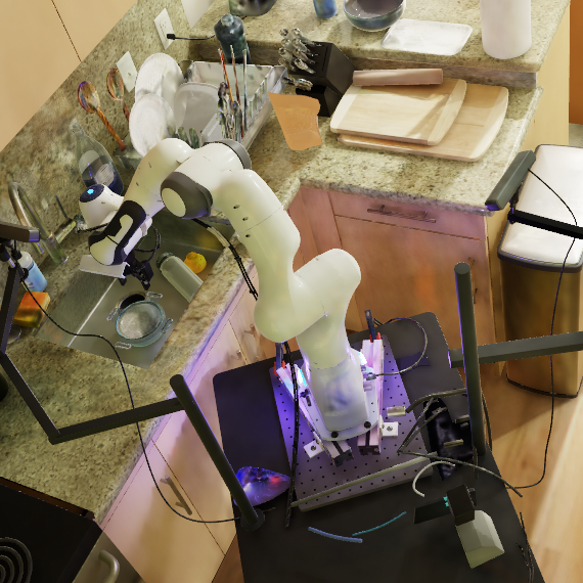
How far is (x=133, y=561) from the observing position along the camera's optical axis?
221.0cm

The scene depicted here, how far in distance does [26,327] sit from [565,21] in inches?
75.79

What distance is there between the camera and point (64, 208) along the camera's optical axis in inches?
102.01

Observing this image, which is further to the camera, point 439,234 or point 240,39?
point 240,39

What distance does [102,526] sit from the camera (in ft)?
6.759

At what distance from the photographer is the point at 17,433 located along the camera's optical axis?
2.169 m

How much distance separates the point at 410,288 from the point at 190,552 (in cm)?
102.0

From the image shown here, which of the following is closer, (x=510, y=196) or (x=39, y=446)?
(x=510, y=196)

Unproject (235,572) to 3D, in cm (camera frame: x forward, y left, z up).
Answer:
(273.5, 17.0, -85.4)

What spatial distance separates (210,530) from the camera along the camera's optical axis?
254.6 cm

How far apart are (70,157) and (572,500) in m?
1.788

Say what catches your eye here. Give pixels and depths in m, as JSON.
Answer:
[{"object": "smaller white plate", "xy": [143, 131], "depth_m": 2.595}, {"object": "large wooden cutting board", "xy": [462, 140], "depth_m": 2.476}, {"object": "dark bowl", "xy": [376, 15], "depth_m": 2.789}, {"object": "small light wooden cutting board", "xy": [431, 102], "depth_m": 2.584}]

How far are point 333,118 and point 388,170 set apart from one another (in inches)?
10.74

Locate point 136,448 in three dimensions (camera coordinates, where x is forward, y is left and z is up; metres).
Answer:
(2.068, 0.359, -0.363)

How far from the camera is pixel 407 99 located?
2616 mm

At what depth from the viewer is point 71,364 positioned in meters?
2.275

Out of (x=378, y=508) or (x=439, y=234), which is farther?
(x=439, y=234)

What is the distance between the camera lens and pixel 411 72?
8.614ft
